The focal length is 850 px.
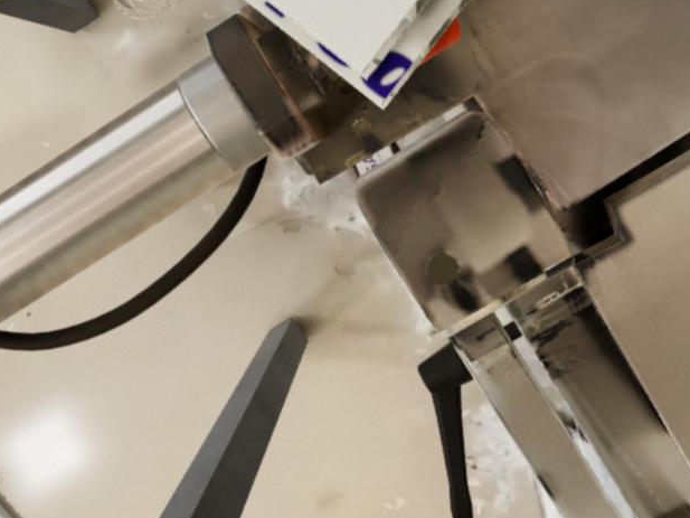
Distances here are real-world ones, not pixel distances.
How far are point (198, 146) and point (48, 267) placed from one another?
0.191 feet

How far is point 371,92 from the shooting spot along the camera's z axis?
207mm

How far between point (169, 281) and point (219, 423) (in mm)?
582

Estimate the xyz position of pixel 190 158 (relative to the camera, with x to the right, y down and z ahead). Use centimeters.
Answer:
(-4.3, -2.8, 23.8)

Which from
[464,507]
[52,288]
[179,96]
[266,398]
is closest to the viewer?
[179,96]

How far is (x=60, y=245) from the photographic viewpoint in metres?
0.244

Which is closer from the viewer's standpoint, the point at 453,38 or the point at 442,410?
the point at 453,38

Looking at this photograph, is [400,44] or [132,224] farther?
[132,224]

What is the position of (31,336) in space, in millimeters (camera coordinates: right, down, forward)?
(-108, 27, 293)

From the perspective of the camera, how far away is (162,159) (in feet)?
0.778

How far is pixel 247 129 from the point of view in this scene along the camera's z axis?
23.6cm

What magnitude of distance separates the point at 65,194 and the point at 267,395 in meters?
0.704

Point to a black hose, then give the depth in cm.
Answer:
[158,290], 29.2 cm

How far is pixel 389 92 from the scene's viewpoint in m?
0.207

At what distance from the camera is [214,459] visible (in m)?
0.729

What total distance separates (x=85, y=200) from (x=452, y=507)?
0.311 metres

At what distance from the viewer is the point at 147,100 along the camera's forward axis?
0.244 metres

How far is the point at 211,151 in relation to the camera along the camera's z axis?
0.238 m
